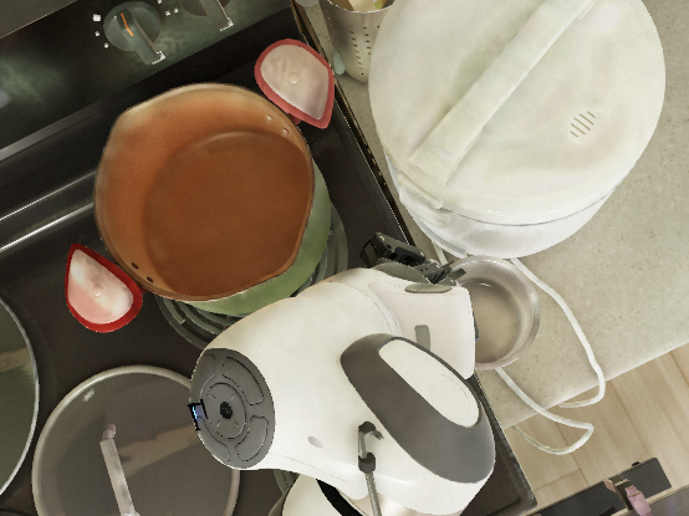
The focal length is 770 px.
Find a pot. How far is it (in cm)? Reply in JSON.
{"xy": [193, 221], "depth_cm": 88.1}
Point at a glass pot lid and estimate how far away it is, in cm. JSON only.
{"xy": [117, 500], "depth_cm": 81.1}
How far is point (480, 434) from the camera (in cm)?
44.2
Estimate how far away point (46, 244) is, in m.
0.917
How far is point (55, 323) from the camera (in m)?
0.904
